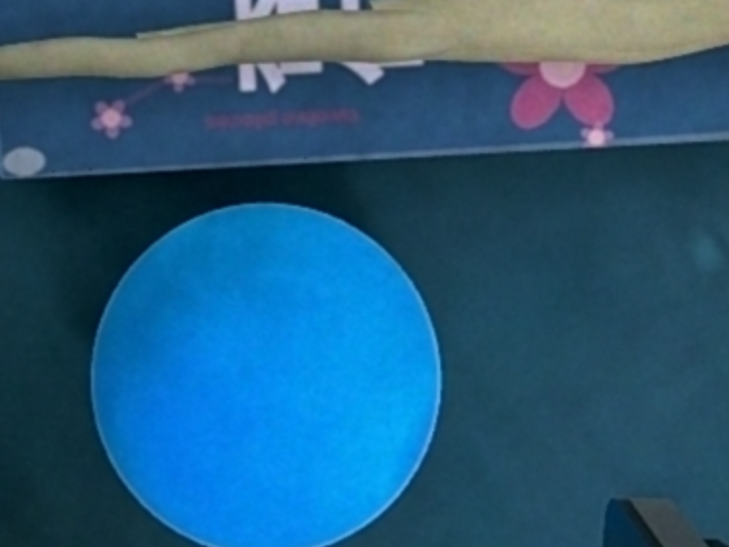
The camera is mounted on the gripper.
Query: From where this photo was taken, how far away is the blue ball @ (326, 350)?
Result: 19.0 cm
Query: depth from camera for the long beige stick @ (609, 30)
Result: 20.4 cm
Query: Estimate the distance from the camera to point (125, 361).
Result: 19.5 cm
Query: how far away is point (235, 400) from the camera in this shot
Result: 18.7 cm
Query: From the camera, how far is point (10, 88)?
Result: 20.2 cm
Query: Estimate how far from the lens point (55, 10) is.
Result: 20.0 cm
